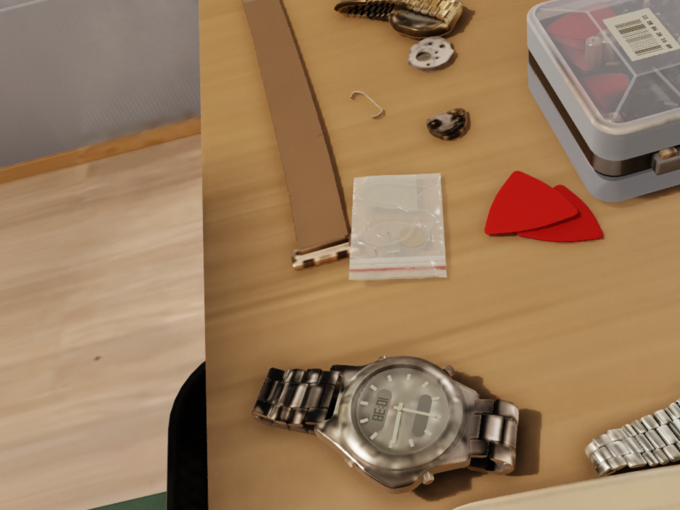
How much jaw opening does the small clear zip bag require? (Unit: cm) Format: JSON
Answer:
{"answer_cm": 4.0}
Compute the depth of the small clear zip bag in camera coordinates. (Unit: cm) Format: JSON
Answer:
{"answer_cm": 30.7}
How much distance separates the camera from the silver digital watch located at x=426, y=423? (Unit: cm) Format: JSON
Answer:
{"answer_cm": 22.7}
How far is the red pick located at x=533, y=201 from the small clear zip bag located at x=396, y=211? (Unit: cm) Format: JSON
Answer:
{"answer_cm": 5.9}
